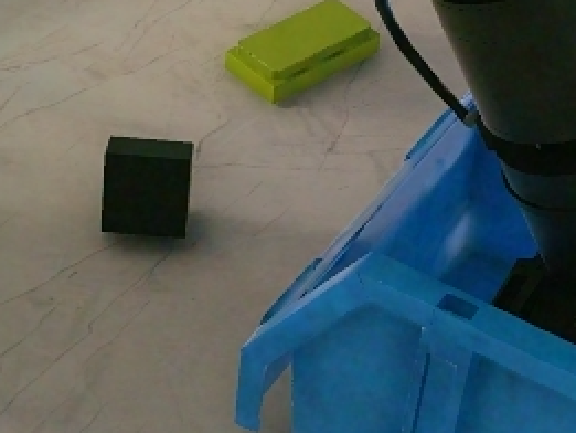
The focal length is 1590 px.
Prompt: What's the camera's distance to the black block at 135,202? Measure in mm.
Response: 595 mm

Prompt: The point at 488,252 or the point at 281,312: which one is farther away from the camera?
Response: The point at 488,252

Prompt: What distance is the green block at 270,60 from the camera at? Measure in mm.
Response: 672 mm

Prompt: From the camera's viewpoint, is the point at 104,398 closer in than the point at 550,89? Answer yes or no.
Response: No

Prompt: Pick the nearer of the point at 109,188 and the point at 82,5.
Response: The point at 109,188

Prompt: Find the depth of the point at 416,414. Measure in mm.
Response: 469 mm

